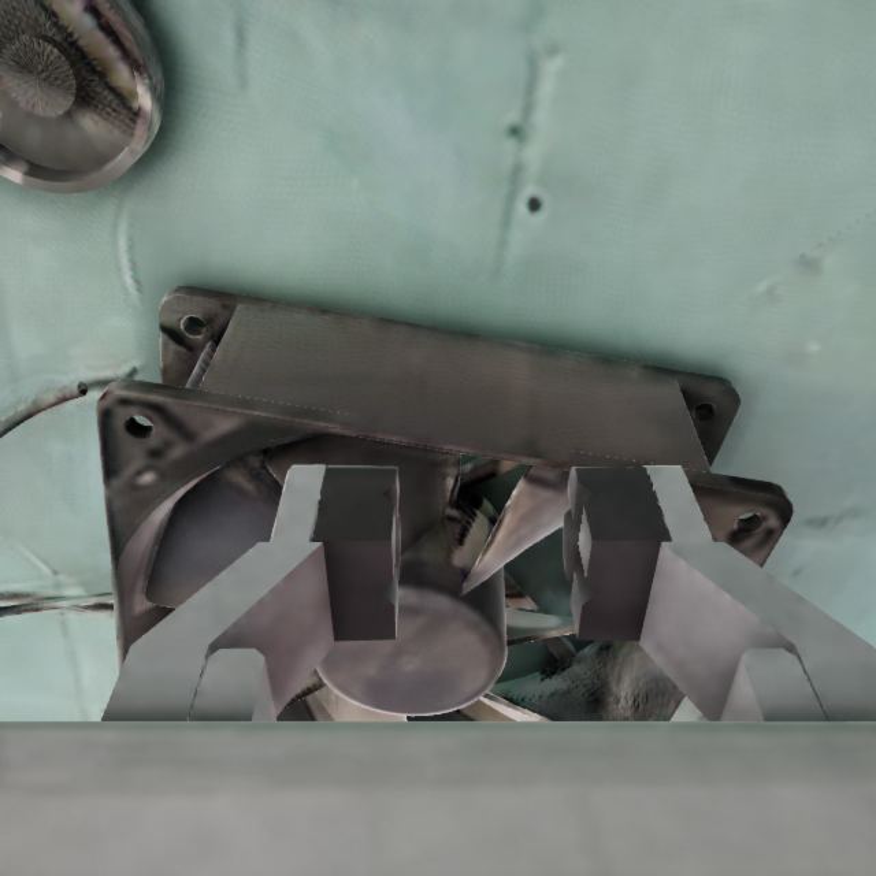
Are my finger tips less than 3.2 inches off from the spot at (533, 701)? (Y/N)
N
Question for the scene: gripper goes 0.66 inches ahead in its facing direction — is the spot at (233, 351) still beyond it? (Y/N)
Y
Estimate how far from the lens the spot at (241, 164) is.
~5.7 inches
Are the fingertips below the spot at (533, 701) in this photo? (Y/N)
N
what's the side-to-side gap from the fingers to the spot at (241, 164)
Left: 1.6 inches
